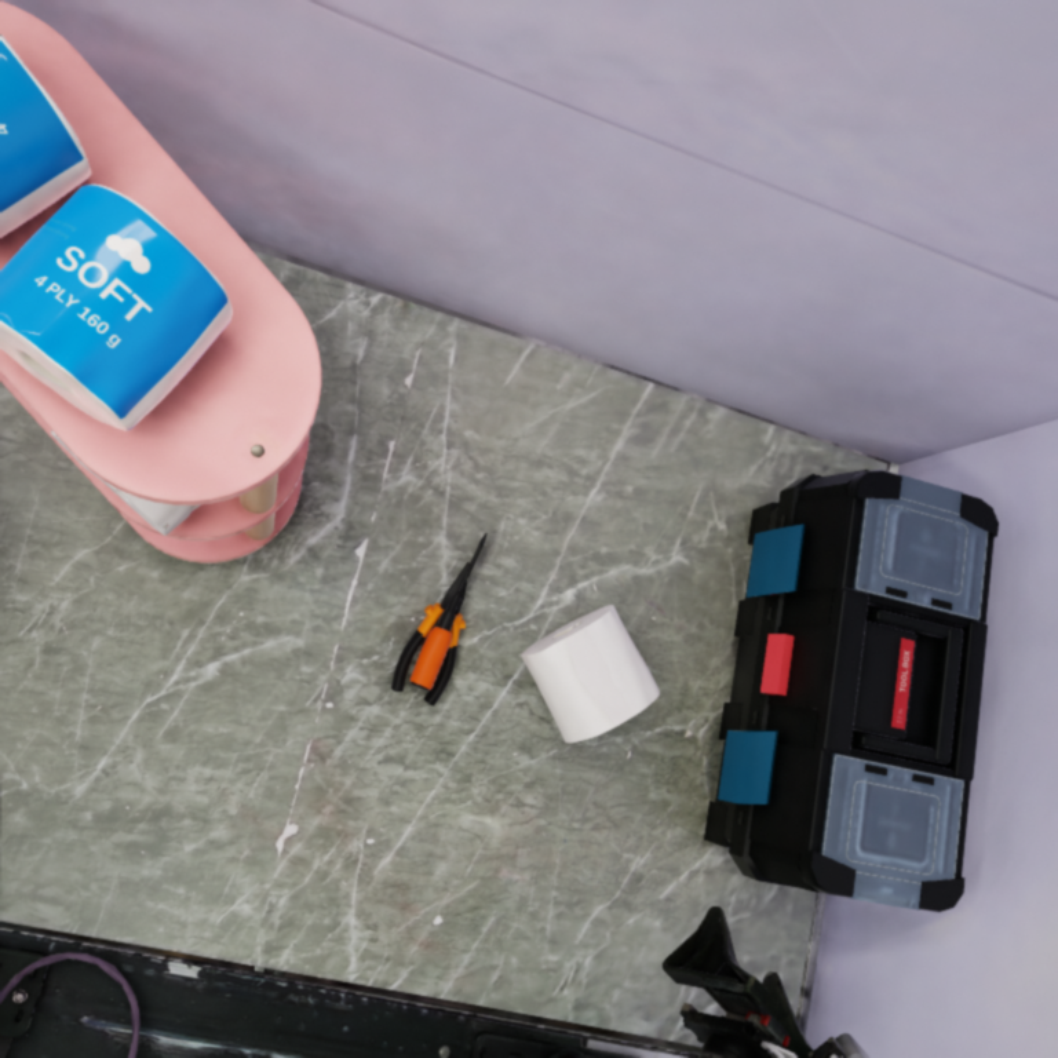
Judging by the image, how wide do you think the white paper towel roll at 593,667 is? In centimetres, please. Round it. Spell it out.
eleven centimetres
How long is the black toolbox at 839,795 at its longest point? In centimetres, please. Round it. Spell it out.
forty-one centimetres
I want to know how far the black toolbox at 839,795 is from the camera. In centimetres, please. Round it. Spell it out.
ninety-one centimetres
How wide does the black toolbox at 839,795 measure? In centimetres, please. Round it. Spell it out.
twenty-five centimetres
